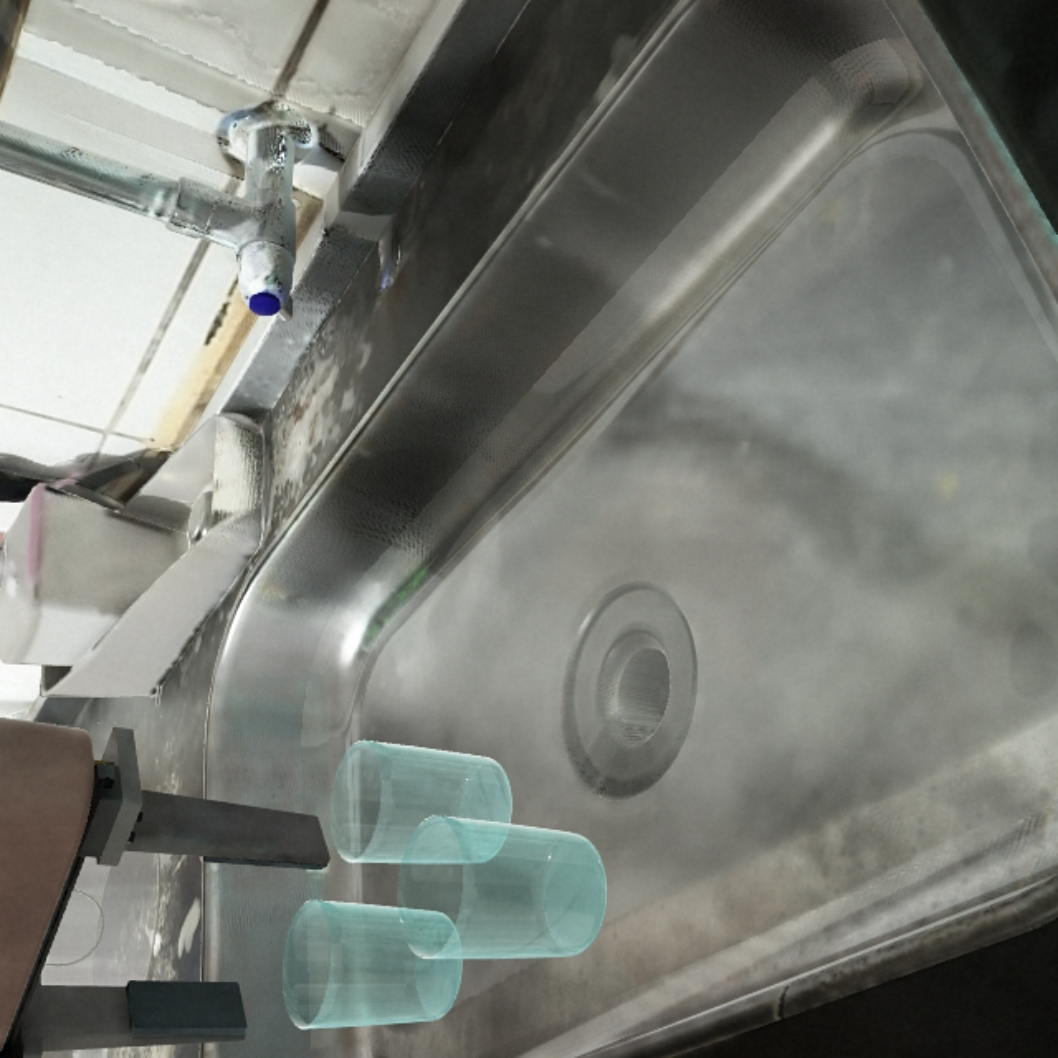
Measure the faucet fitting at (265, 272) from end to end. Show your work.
Real span ≈ 3.4 cm
Edges: (264, 315), (266, 243)
Span in the image = √((266 - 264)² + (315 - 243)²) = 72 px
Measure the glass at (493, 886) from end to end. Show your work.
Real span ≈ 8.7 cm
Edges: (398, 886), (606, 886)
Span in the image = 606 - 398 = 208 px
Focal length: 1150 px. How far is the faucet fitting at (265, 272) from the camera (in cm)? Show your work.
Distance from the camera = focal length × real span / span in the image = 1150 × 3.4 / 72 = 54.3 cm
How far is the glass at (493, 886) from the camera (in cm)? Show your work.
Distance from the camera = focal length × real span / span in the image = 1150 × 8.7 / 208 = 48.1 cm
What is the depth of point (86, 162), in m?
0.504
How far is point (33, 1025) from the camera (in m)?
0.397
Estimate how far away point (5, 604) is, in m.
0.721
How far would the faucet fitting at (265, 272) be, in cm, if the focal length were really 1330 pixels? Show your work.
Distance from the camera = focal length × real span / span in the image = 1330 × 3.4 / 72 = 62.8 cm
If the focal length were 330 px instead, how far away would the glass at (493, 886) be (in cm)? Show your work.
Distance from the camera = focal length × real span / span in the image = 330 × 8.7 / 208 = 13.8 cm
